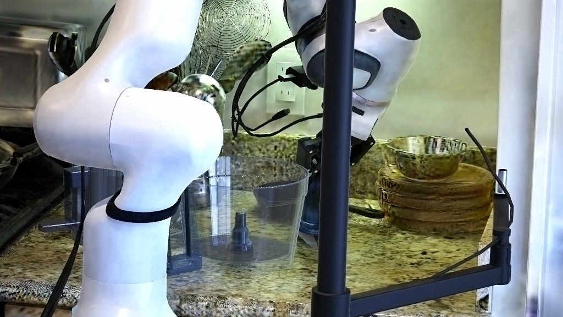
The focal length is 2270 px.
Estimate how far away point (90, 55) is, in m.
3.069
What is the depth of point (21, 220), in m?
3.626
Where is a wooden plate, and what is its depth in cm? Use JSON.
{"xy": [442, 213], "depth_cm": 368.2}
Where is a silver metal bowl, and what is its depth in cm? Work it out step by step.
Position in the image: (431, 163)
Endpoints: (392, 156), (461, 160)
Apparent span = √((461 - 392)² + (160 - 156)²) = 69 px
True span ≈ 11.3 cm
Distance = focal length · true span / apparent span = 2270 · 11.3 / 69 = 371.8 cm
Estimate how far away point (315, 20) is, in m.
3.408
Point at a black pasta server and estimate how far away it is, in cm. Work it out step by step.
Position in the image: (62, 57)
Endpoints: (62, 35), (62, 73)
Apparent span = 73 - 35 = 38 px
True span ≈ 6.1 cm
Distance = focal length · true span / apparent span = 2270 · 6.1 / 38 = 364.4 cm
